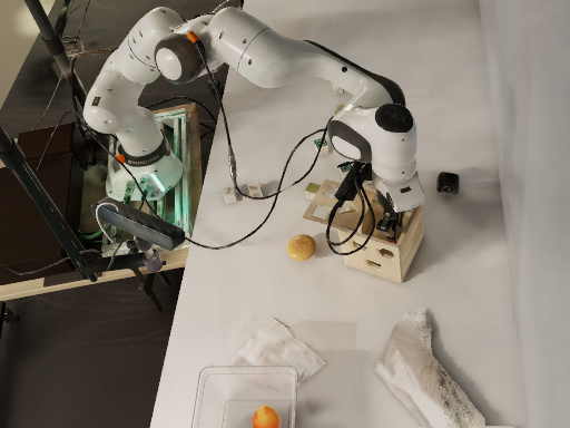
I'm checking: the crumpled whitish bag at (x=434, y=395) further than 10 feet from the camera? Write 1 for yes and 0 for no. 0
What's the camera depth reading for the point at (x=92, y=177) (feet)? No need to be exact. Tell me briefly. Close to 7 feet.
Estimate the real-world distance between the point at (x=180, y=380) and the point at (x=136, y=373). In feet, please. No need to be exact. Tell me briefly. Around 4 feet, point to point.
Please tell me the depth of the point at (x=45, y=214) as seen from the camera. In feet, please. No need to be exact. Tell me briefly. Close to 4 feet.
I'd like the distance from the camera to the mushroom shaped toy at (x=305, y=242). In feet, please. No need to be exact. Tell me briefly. Somewhere near 5 feet.
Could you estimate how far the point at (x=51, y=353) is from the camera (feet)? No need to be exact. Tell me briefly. Its depth is about 9 feet.
